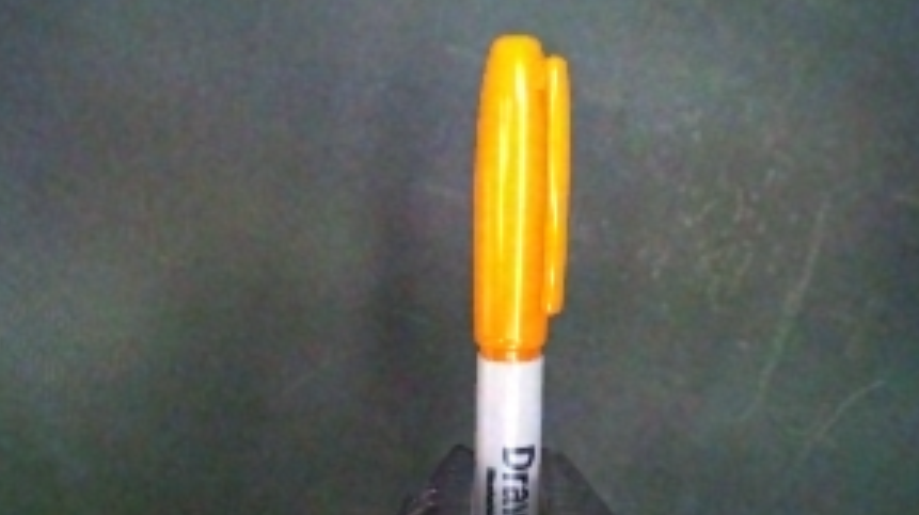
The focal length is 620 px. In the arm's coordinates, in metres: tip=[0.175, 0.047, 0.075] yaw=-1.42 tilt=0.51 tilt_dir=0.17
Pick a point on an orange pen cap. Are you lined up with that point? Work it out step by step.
Orange pen cap: pixel (526, 116)
Going straight down, the gripper lands at: (498, 343)
Error right in the picture ≈ 0.002 m
Error up in the picture ≈ 0.063 m
Picture right, in the arm's axes = (cos(yaw), sin(yaw)) = (cos(-1.42), sin(-1.42)) = (0.150, -0.989)
Picture up, in the arm's axes = (-sin(yaw), cos(yaw)) = (0.989, 0.150)
Move = error right × picture right + error up × picture up = 0.002 × (0.150, -0.989) + 0.063 × (0.989, 0.150) = (0.063, 0.007) m
Target = tip + move = (0.175, 0.047) + (0.063, 0.007) = (0.238, 0.054) m
Length of the move = √(0.063² + 0.007²) = 0.063 m
Lined up (within 0.02 m)? 0.063 ≥ 0.02, so no
